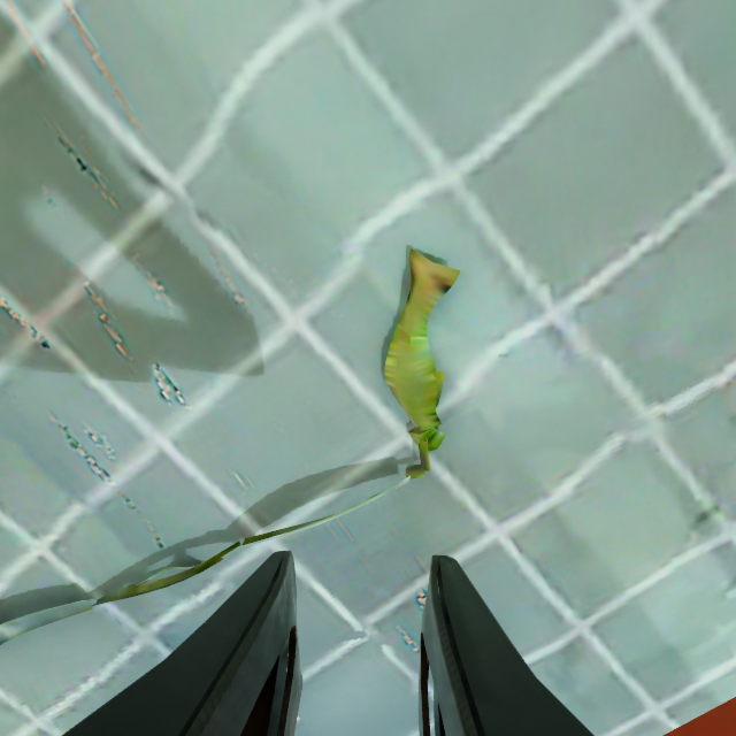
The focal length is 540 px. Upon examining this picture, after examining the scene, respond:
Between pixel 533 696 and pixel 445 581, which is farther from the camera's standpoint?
pixel 445 581

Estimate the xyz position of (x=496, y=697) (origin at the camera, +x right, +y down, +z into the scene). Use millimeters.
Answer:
(13, 34, 56)

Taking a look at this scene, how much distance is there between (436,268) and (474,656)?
8.0 cm

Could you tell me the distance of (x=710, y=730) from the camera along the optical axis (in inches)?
16.03

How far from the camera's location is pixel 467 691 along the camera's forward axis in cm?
5.7

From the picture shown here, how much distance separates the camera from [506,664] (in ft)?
0.203

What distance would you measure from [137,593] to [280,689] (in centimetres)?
7.8

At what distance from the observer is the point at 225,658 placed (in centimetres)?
6.2

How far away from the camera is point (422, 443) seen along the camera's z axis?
0.135 meters

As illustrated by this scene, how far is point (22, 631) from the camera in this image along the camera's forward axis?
153 millimetres

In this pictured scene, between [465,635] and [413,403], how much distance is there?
67 mm

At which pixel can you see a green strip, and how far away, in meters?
(419,404), 0.130 meters

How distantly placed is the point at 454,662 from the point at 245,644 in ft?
0.081

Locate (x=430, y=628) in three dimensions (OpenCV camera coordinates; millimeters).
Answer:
(9, 37, 78)

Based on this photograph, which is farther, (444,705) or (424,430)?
(424,430)

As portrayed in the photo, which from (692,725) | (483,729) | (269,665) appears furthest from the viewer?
(692,725)

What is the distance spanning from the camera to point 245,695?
0.063m

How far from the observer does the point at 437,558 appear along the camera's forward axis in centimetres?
9.1
